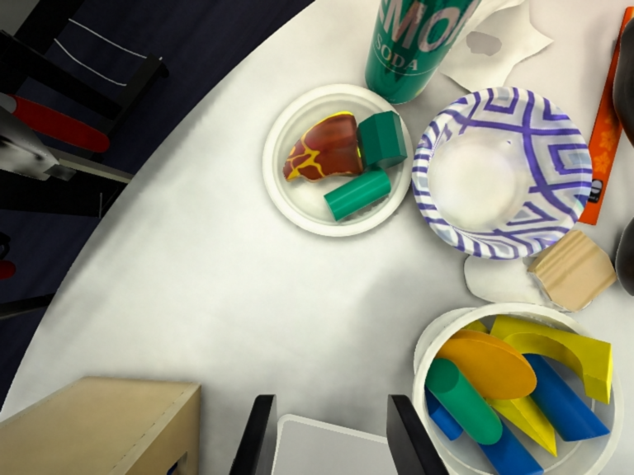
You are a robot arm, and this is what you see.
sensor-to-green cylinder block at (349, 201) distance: 189 mm
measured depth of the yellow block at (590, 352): 139 mm
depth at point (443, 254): 214 mm
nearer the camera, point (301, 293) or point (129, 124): point (301, 293)
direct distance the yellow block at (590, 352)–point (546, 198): 129 mm
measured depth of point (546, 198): 190 mm
